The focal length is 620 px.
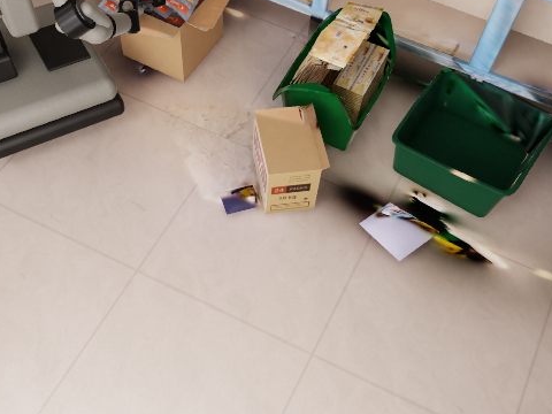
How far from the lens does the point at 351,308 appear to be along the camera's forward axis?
190.8 cm

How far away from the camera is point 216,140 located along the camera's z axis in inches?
88.66

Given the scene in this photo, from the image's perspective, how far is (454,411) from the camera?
174.1 centimetres

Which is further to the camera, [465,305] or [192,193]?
[192,193]

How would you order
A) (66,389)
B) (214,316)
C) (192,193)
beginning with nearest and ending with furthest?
(66,389), (214,316), (192,193)

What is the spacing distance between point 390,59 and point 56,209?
128.7 cm

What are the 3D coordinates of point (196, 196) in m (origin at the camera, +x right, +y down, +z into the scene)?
(-0.271, -0.029, 2.109)

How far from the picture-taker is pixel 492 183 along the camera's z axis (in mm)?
2224

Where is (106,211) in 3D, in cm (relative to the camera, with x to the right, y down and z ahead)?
(-56.2, 2.0, 205.0)

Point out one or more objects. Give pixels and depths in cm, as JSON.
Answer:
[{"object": "flat lilac rectangle", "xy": [391, 225], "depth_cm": 202.9}, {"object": "dark green crate", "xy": [457, 124], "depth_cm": 236.9}, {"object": "brown cardboard carton", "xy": [280, 198], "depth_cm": 202.5}]

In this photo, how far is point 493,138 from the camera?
2.344m

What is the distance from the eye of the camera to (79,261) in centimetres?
193.4

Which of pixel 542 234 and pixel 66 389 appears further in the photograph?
pixel 542 234

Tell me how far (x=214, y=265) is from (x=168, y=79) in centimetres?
81.6

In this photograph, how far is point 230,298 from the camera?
1.898m

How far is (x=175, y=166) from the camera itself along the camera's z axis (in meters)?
2.175

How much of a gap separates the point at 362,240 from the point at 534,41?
3.389ft

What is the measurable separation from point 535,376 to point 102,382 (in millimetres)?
1285
